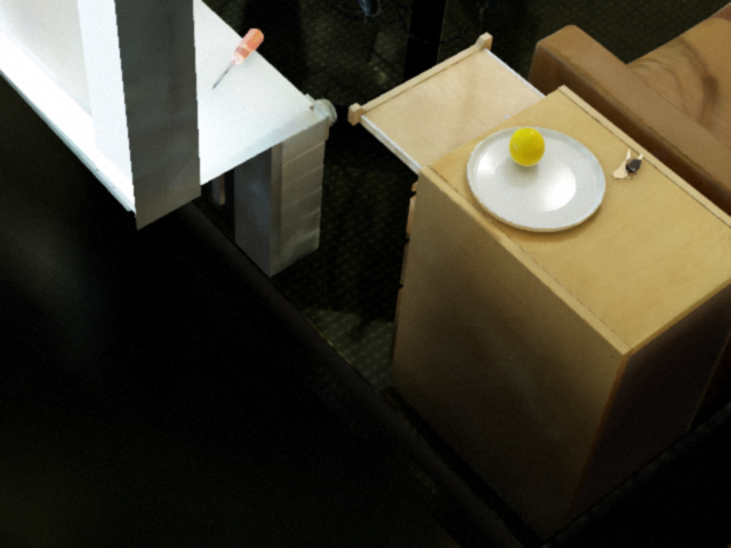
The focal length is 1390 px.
How far is point 501,161 from me, looking through this camera? -> 8.9 ft
How far is the red screwdriver at pixel 250,38 from me, looking through this camera? -> 9.1 ft
How far is the yellow fruit at pixel 532,140 from me, looking through this camera? -> 8.7 ft
How far is the keys at pixel 618,174 from me, looking through this camera? -> 8.9 ft
How far is point 434,123 from me, looking through this camera? -> 9.3 ft
How far is point 319,198 from me, looking through this camera? -> 10.3 ft
closer to camera: point 399,17 or point 546,183? -> point 546,183
